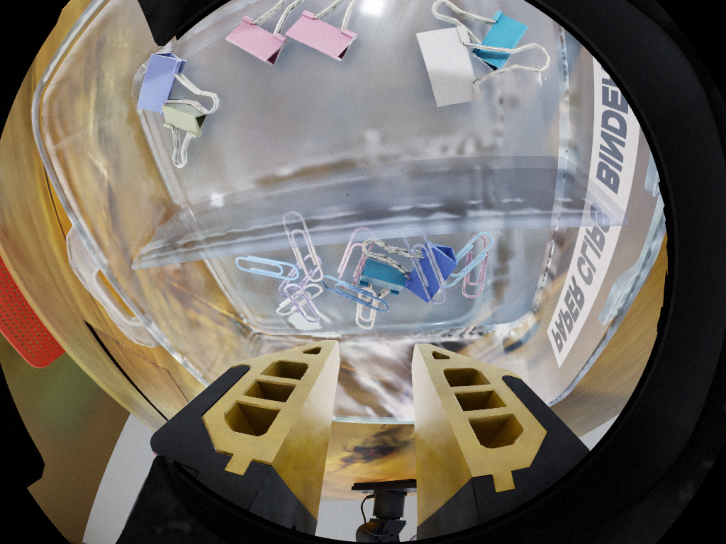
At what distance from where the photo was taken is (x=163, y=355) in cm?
19.1

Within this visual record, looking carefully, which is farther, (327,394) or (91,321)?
(91,321)

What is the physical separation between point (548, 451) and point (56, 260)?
1.102 ft

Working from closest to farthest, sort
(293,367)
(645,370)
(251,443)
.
(645,370) < (251,443) < (293,367)

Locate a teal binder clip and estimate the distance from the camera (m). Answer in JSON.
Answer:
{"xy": [387, 281], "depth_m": 0.093}

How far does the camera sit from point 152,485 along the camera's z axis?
0.028 feet

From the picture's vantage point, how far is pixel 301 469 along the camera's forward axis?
0.052m

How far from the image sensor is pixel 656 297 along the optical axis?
0.297 feet

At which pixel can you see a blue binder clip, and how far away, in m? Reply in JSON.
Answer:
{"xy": [411, 280], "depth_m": 0.094}

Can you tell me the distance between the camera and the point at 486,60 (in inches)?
1.90

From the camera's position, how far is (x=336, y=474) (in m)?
0.427

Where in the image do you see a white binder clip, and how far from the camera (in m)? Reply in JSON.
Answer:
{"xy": [454, 73], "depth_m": 0.050}

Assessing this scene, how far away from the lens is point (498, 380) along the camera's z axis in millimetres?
63

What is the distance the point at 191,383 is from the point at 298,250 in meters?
0.227

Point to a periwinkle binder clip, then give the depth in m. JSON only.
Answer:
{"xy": [161, 69], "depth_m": 0.052}

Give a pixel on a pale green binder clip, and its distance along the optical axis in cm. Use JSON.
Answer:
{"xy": [172, 112], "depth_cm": 6.1}

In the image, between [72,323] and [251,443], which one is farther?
[72,323]

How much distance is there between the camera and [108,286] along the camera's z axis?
0.142m

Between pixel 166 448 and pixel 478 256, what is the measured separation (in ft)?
0.320

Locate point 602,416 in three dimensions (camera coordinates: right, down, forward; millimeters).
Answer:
(269, 163, 195)

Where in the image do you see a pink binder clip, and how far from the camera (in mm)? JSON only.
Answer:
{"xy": [258, 47], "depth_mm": 51}

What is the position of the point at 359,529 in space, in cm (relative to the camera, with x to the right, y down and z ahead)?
(-0.8, 50.9, 37.5)

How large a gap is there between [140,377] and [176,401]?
60 millimetres
